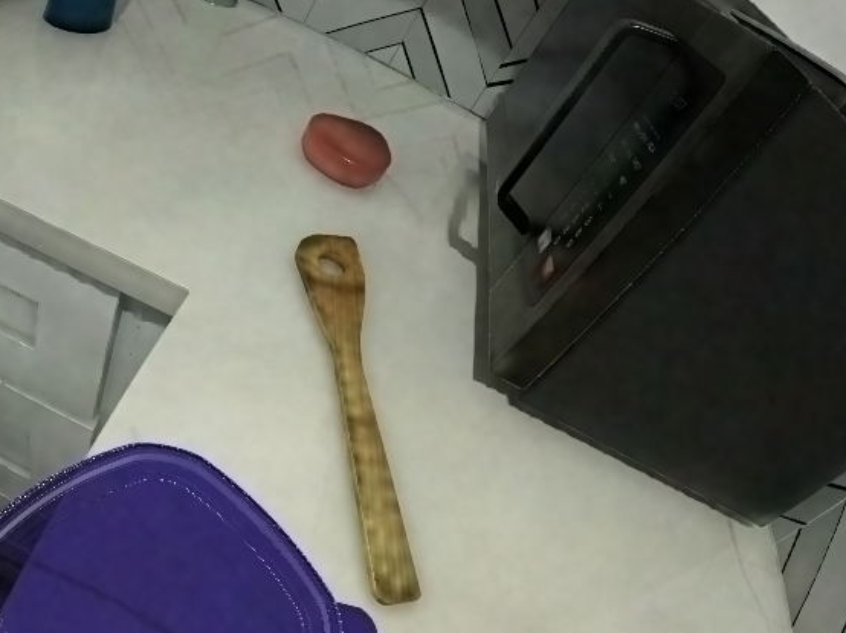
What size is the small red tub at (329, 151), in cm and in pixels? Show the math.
True size ≈ 9.1 cm
Edge pixels: (304, 129), (386, 170)
Apparent size = √((386 − 304)² + (170 − 129)²) = 92 px
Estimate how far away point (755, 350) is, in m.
0.37
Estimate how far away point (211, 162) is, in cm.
50.0
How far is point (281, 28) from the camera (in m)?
0.80
